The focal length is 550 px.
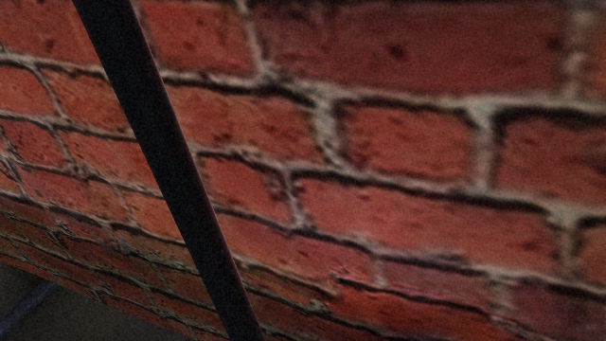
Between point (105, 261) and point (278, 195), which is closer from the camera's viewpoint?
point (278, 195)

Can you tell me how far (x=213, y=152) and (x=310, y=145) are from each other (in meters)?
0.100

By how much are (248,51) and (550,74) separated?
7.34 inches

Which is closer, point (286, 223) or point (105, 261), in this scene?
point (286, 223)

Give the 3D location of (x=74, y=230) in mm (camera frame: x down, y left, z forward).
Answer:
(77, 292, 699)

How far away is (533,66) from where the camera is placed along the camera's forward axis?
0.286 metres

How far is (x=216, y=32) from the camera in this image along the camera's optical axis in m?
0.370

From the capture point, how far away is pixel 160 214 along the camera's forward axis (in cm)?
57.1

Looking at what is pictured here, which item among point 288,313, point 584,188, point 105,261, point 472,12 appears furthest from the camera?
point 105,261

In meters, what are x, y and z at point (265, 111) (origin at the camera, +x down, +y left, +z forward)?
(-0.043, 0.027, 0.395)

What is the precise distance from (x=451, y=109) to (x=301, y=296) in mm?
277

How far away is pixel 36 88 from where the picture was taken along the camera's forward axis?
0.529m

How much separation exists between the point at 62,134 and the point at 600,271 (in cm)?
50.0

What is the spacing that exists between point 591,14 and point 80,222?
0.597 meters

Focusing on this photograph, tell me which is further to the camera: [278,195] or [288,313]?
[288,313]

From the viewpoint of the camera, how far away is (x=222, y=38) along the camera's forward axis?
370 millimetres

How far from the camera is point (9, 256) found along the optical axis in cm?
92.2

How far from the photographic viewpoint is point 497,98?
307 millimetres

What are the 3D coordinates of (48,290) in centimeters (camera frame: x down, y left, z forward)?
(39.0, 82.8, 178.6)

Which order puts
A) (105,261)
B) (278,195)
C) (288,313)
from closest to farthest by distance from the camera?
1. (278,195)
2. (288,313)
3. (105,261)

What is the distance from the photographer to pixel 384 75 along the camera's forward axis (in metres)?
0.328

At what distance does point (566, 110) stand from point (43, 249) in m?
0.756

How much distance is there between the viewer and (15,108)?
1.854ft
